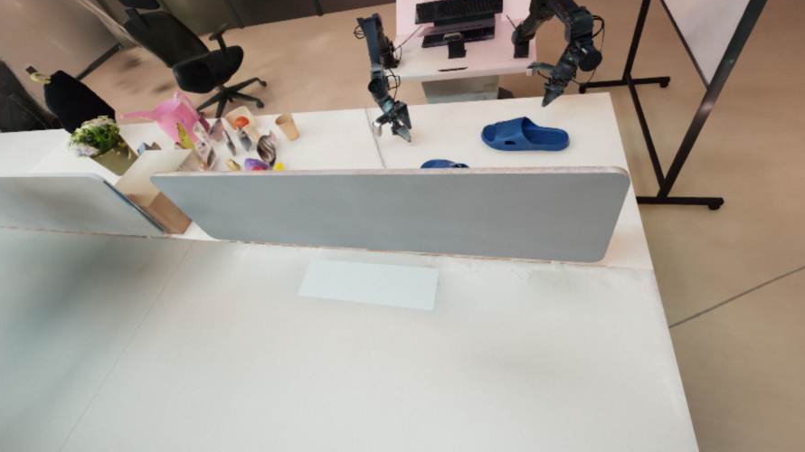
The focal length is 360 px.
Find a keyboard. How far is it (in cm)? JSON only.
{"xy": [440, 7], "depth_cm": 185.4}
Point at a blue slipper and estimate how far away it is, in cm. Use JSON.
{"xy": [517, 128], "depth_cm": 117.1}
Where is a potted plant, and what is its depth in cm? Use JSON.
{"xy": [97, 147], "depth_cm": 154.5}
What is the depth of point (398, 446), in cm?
75.5
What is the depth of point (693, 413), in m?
1.243
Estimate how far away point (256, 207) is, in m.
1.022
